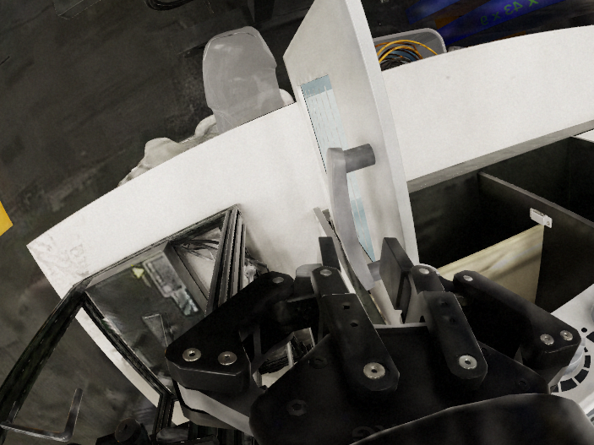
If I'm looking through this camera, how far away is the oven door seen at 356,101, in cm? Roughly 17.8 centimetres.
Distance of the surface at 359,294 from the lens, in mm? Roughly 345 millimetres.
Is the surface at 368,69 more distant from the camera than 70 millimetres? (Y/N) Y.
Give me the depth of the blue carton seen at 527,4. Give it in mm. Roughly 636 millimetres.
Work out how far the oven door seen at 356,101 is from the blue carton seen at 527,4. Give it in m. Roughly 0.959 metres.
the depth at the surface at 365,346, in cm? Roughly 7.9 centimetres.
